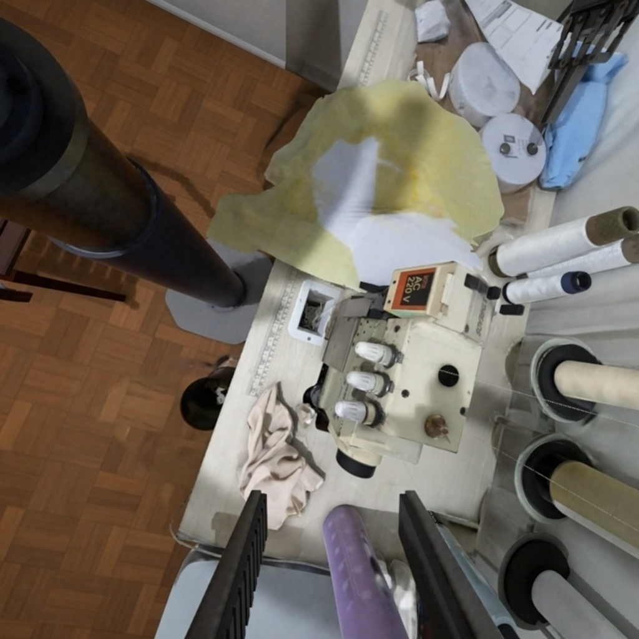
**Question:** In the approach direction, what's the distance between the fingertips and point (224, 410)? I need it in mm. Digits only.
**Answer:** 256

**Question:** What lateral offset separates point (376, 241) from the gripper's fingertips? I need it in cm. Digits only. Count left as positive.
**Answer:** -7.8

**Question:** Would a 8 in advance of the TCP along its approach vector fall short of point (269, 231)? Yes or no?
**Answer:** Yes

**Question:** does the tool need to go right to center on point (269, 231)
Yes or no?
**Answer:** No

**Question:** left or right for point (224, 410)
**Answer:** left

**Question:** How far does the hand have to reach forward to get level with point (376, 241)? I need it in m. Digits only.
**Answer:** 0.228

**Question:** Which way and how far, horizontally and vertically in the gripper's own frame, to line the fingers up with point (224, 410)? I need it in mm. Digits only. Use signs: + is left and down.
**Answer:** [166, 86]

